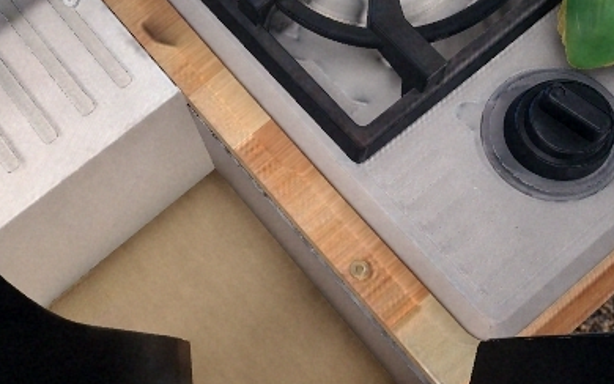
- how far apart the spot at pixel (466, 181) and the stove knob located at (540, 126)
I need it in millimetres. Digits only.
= 29
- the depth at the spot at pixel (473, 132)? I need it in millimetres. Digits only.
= 235
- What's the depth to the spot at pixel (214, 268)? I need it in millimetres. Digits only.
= 327
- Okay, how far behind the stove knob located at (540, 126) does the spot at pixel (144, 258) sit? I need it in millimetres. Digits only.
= 111
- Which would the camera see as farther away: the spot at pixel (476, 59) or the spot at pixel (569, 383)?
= spot at pixel (476, 59)
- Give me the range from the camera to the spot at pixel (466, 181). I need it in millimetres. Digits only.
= 230
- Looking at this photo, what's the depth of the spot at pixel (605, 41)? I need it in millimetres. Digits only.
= 221
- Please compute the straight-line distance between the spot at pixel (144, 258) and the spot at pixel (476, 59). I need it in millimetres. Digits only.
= 191
